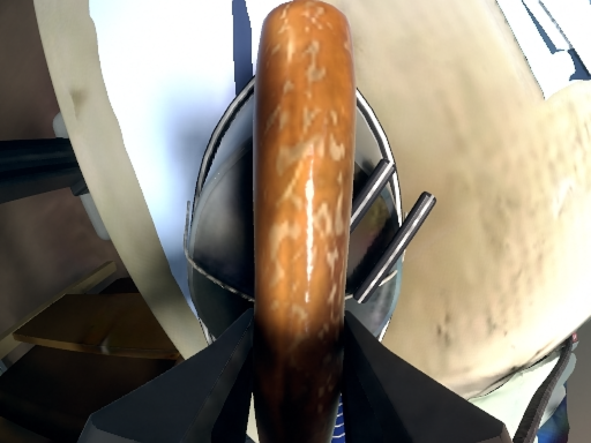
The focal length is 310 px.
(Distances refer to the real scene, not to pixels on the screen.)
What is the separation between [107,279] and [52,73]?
3.660 ft

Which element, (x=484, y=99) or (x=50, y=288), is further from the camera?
(x=50, y=288)

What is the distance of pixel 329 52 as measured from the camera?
3.06 inches

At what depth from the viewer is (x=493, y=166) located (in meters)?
0.192

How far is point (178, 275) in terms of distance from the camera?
0.704 ft

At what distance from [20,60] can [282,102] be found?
64.65 inches

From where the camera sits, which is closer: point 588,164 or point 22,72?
point 588,164

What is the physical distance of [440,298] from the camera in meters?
0.217

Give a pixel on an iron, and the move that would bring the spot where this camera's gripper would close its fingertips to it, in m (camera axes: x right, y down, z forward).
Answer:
(285, 233), offset (-0.004, -0.035, -0.029)

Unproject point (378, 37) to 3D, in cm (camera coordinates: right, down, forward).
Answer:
(5.6, -12.4, 17.5)

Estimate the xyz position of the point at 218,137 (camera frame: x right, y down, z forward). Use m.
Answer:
(-0.044, -0.048, 0.166)

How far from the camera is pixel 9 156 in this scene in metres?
0.403

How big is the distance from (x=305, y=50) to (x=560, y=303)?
1.078ft

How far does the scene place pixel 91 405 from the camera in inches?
15.30

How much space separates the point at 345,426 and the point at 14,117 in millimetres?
1638

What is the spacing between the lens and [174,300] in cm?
22.3

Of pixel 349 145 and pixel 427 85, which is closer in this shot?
pixel 349 145

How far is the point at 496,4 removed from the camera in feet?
0.527
